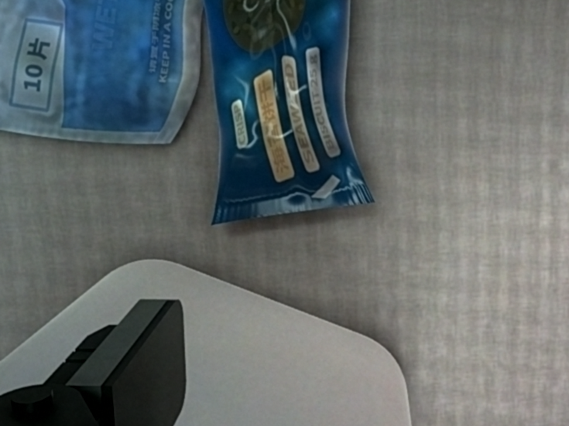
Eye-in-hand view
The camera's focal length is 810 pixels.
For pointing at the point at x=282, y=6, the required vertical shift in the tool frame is up.
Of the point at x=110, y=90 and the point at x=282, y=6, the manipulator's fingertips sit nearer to the point at x=282, y=6.
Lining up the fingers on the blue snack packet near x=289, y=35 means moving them 1.3 in left and 2.1 in up.
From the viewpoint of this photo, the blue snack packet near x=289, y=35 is 10.7 in away.
